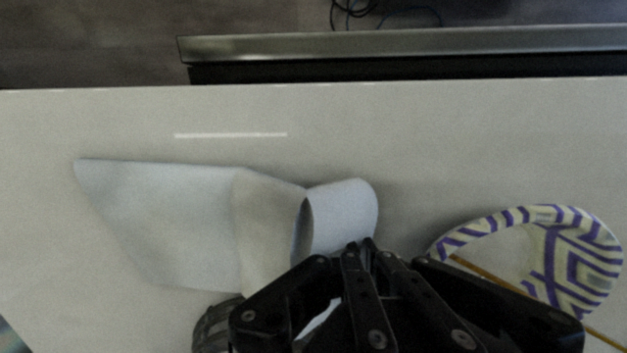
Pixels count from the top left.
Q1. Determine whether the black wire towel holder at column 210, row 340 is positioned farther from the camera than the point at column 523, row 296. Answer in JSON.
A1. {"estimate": true}

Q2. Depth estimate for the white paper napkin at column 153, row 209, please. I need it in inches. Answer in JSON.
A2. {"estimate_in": 6.2}

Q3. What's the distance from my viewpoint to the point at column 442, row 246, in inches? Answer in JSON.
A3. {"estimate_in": 5.4}

